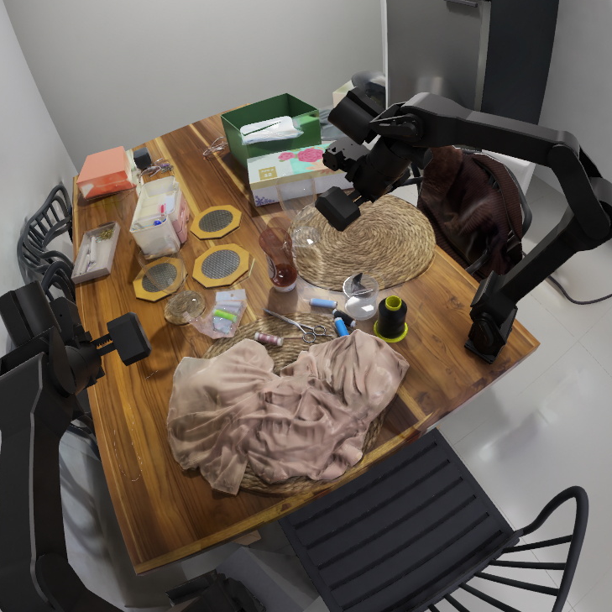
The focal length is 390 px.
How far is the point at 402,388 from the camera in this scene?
2.135 ft

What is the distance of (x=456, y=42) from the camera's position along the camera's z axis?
144.0 cm

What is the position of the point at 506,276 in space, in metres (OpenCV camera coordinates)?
(0.312, -0.045, 0.545)

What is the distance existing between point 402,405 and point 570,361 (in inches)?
49.13

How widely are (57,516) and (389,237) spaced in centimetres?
83.1

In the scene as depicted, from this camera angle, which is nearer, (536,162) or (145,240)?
(536,162)

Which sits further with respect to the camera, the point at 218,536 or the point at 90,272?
the point at 90,272

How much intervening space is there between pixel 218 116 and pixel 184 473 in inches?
55.47

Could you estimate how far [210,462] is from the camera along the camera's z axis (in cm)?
58.9

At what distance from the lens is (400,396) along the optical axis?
641mm

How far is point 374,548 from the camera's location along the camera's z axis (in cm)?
72.6

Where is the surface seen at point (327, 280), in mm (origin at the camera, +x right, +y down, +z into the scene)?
(46, -53, 817)

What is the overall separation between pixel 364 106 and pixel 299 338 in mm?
434

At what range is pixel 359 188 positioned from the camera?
22.33 inches

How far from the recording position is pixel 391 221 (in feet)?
3.001

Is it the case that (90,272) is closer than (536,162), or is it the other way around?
(536,162)

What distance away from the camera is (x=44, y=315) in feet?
1.091
